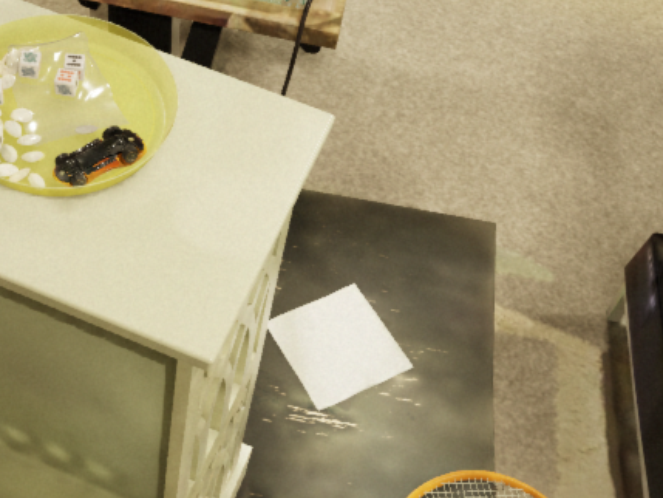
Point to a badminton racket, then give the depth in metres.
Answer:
(439, 480), 1.527 metres

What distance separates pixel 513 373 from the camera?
6.943 feet

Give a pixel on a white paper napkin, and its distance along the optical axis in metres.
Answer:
(343, 334), 1.651 metres

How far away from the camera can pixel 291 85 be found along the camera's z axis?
248.7cm

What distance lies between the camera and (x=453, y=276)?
5.745 feet

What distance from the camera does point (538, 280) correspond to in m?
2.27

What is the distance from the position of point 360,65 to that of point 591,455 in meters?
1.05

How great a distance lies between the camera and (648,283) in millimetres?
2016

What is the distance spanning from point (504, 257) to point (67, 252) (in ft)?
5.27

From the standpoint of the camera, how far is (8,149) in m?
0.82

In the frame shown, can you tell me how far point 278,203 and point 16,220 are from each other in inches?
7.81

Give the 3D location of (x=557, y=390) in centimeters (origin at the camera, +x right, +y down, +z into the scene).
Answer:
(42.9, 27.0, 210.8)

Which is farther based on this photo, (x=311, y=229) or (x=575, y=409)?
(x=575, y=409)

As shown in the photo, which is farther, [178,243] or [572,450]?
[572,450]

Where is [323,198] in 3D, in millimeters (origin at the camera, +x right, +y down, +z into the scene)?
(-13, -83, 1801)

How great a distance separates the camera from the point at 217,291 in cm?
78.3

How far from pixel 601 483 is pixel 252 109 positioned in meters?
1.35

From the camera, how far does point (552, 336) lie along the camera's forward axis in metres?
2.18

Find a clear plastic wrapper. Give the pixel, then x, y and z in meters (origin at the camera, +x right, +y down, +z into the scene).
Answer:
(59,90), at (-0.214, -0.125, 0.846)
